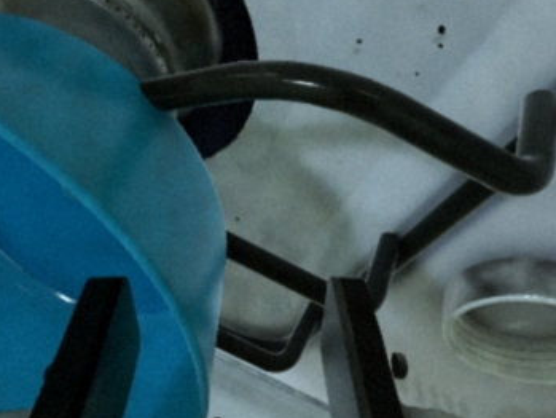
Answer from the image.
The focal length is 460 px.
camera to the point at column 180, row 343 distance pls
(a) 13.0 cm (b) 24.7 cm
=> (a)
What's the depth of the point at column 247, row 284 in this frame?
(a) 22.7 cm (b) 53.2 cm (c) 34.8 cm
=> (a)
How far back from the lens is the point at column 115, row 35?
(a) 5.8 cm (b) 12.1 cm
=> (b)
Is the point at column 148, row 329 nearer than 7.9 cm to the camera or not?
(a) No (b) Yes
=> (a)
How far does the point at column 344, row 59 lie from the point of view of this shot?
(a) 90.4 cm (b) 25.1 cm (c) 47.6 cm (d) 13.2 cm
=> (d)
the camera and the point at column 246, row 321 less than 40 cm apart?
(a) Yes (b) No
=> (a)
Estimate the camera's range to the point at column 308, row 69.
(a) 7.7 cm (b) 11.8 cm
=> (a)
